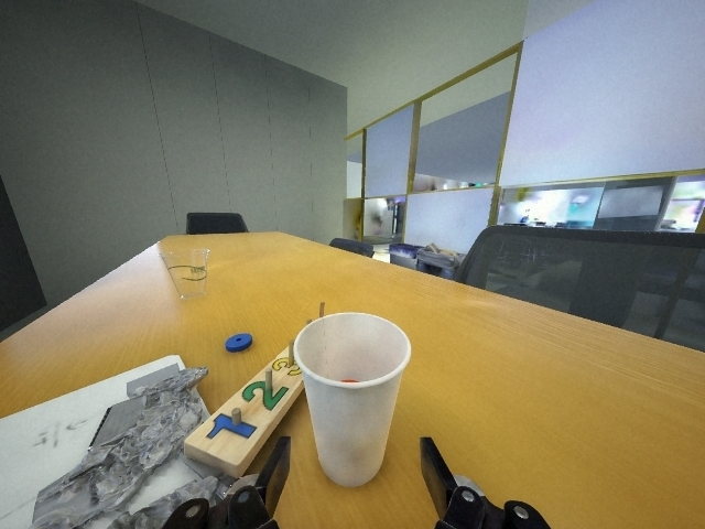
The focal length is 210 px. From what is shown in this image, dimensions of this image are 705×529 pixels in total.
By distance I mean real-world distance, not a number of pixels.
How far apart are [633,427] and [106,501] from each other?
45.6 centimetres

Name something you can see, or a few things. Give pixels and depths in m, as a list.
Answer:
- white cup (371,354): 0.201 m
- large grey crumpled tape (112,475): 0.151 m
- white board (28,435): 0.181 m
- wooden number peg board (243,413): 0.185 m
- clear cup (194,260): 0.465 m
- blue disc (243,341): 0.317 m

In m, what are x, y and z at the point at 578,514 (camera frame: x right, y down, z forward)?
(0.160, 0.176, 0.145)

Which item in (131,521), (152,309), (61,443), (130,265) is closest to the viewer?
(131,521)

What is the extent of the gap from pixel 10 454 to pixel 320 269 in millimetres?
633

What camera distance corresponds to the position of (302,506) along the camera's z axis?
0.482ft

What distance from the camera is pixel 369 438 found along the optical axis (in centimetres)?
14.1

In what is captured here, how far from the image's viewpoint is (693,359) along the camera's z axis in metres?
0.307

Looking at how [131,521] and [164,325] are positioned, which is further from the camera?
[164,325]

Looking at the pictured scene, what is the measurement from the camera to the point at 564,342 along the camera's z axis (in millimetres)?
345

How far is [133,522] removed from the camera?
12.1 centimetres

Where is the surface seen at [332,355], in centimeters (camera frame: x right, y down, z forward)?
(-2.0, 8.8, 20.1)

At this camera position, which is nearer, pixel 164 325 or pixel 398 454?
pixel 398 454

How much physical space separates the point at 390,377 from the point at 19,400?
406 mm

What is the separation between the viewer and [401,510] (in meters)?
0.146

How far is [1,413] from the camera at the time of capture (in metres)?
0.210

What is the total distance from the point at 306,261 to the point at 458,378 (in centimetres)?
72.0

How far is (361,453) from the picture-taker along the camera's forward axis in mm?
145
